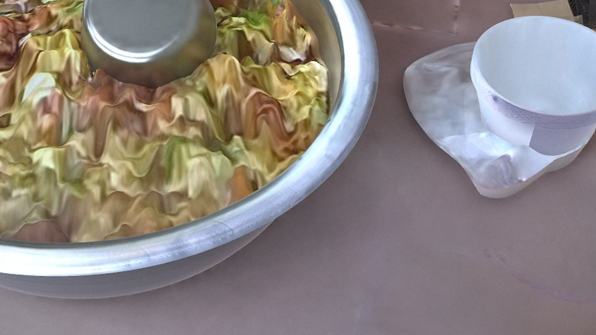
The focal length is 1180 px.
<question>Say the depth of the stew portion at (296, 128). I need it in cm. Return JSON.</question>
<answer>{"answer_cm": 109.1}</answer>
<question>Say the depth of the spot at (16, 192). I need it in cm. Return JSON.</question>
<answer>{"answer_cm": 102.8}</answer>
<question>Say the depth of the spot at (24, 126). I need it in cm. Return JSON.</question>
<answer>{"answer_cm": 106.9}</answer>
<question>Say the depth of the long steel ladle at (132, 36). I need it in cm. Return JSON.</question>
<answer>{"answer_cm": 107.7}</answer>
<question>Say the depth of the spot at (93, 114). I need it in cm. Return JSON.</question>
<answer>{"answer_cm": 108.8}</answer>
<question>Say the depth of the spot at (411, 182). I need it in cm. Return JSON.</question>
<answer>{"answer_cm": 118.3}</answer>
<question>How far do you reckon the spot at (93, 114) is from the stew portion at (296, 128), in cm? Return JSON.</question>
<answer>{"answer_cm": 18.9}</answer>
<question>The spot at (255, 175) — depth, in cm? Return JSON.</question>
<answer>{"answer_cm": 105.5}</answer>
